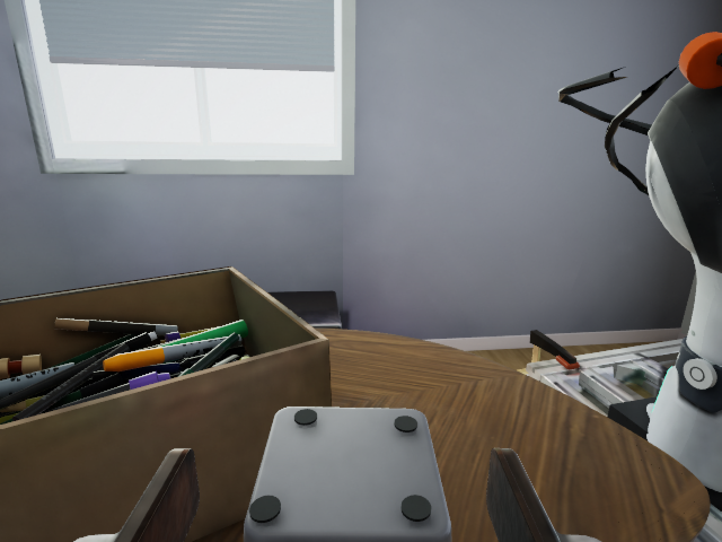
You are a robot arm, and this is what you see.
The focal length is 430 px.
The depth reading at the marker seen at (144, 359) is 13.0 in.
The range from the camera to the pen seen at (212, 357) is 13.6 in.
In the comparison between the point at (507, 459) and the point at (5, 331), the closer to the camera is the point at (507, 459).
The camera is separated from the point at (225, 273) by 16.5 in.
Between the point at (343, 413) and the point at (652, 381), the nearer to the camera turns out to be the point at (343, 413).
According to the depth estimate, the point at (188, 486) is 4.9 in from the camera.
